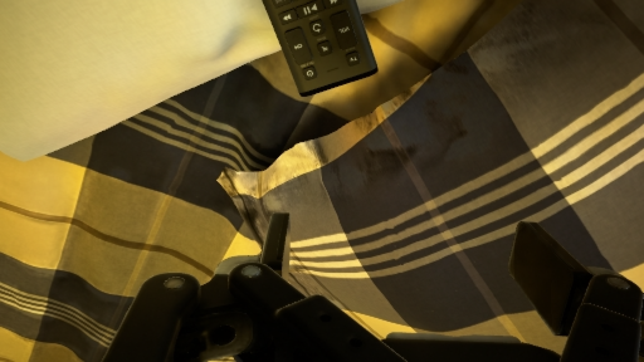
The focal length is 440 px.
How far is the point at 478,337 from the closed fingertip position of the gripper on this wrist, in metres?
0.075

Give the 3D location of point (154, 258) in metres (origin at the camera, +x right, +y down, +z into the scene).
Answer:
(-0.181, 0.084, 0.475)

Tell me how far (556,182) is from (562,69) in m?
0.063

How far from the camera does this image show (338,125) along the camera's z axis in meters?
0.378

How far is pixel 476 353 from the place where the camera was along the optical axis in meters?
0.092

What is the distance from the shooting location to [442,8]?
0.313 metres

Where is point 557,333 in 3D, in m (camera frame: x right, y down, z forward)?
(0.070, 0.045, 0.130)

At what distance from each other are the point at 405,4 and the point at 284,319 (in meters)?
0.278

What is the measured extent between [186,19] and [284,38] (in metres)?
0.055

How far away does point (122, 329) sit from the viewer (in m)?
0.091

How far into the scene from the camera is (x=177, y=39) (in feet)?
0.834

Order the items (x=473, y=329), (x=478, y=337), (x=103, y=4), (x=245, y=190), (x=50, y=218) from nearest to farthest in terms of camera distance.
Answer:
1. (x=478, y=337)
2. (x=103, y=4)
3. (x=473, y=329)
4. (x=245, y=190)
5. (x=50, y=218)

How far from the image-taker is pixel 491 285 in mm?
297

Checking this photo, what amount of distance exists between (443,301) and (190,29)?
0.796ft

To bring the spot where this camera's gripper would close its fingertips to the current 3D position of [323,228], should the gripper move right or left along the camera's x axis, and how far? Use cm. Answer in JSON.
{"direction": "left", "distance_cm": 2.8}

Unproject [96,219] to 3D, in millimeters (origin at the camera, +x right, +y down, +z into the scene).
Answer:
(-223, 38, 434)

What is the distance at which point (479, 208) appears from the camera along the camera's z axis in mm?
274

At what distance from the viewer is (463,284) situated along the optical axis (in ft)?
0.993

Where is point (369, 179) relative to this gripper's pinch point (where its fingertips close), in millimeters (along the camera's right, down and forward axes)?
(2, -18, 123)

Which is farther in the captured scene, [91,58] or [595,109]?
[91,58]

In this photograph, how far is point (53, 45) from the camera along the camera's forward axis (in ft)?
0.846

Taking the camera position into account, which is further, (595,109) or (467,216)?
(467,216)

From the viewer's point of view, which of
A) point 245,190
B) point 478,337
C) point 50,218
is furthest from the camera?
point 50,218

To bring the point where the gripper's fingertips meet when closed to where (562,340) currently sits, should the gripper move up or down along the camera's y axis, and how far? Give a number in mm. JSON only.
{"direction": "down", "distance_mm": 92}

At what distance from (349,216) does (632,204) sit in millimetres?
169

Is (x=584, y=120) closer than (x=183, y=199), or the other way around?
(x=584, y=120)

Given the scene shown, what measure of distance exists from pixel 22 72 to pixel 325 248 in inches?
9.25
